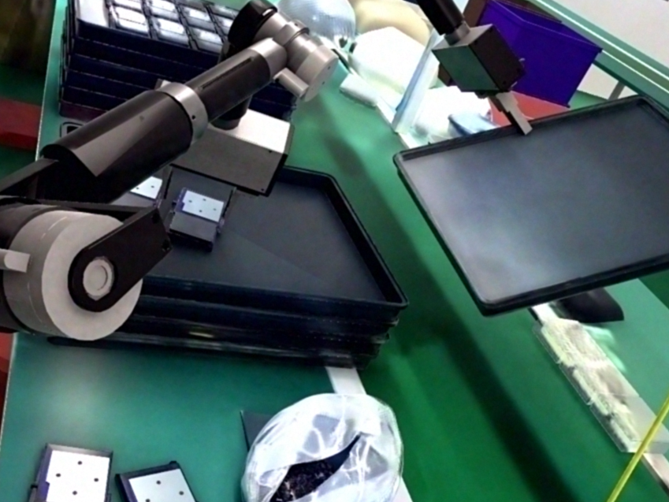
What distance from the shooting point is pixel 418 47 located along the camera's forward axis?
7.456 feet

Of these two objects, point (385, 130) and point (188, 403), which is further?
point (385, 130)

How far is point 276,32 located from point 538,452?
2.089ft

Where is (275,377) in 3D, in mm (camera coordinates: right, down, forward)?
(-71, 150, 864)

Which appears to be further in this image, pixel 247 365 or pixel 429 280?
pixel 429 280

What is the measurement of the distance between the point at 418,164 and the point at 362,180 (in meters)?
0.429

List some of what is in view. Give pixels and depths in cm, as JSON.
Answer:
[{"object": "clear plastic bag", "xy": [367, 442], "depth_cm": 72.4}, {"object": "black tray", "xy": [569, 213], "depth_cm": 94.9}]

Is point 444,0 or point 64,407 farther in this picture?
point 444,0

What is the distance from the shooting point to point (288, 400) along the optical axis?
83.8 cm

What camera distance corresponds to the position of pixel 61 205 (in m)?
0.390

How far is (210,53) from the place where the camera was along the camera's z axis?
1.238 m

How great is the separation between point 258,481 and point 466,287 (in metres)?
0.353

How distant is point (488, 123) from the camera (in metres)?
1.866

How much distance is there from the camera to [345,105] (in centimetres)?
185.4

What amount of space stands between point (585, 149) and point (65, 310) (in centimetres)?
88.9

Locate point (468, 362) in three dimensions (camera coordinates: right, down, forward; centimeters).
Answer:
(19.5, 16.2, 106.3)

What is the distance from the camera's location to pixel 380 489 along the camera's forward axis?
68.3 cm

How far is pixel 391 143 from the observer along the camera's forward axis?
1.739m
